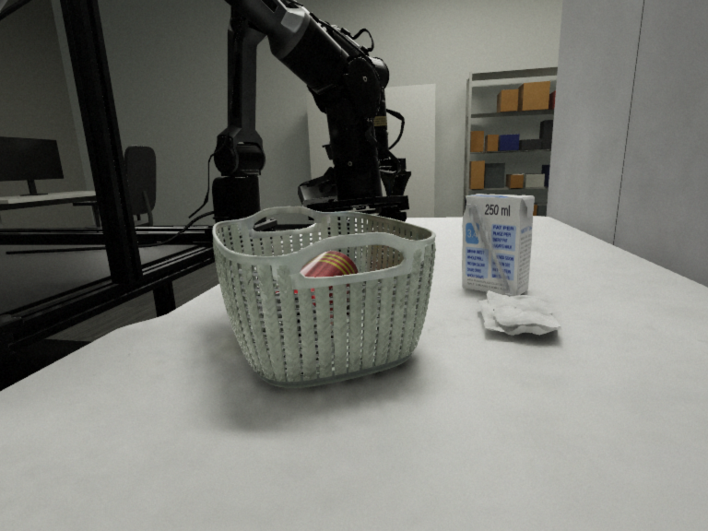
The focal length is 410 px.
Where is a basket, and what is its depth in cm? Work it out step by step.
Location: (396, 305)
Opposite edges: (224, 302), (430, 287)
Size in the image = sqrt((430 - 224)^2 + (302 - 287)^2) = 207 px
Physical size ≈ 14.0 cm
Distance from the camera = focal length * physical size / size in the image = 410 * 14.0 / 207 = 27.7 cm
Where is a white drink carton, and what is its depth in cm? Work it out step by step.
Location: (482, 255)
Opposite edges: (462, 242), (530, 246)
Size in the image = sqrt((530 - 462)^2 + (246 - 242)^2) = 68 px
Physical size ≈ 7.1 cm
Distance from the camera = focal length * physical size / size in the image = 410 * 7.1 / 68 = 42.8 cm
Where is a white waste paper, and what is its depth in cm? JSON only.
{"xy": [527, 316], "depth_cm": 33.3}
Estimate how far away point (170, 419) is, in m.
0.24
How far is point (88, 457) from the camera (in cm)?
21.5
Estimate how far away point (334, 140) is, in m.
0.49
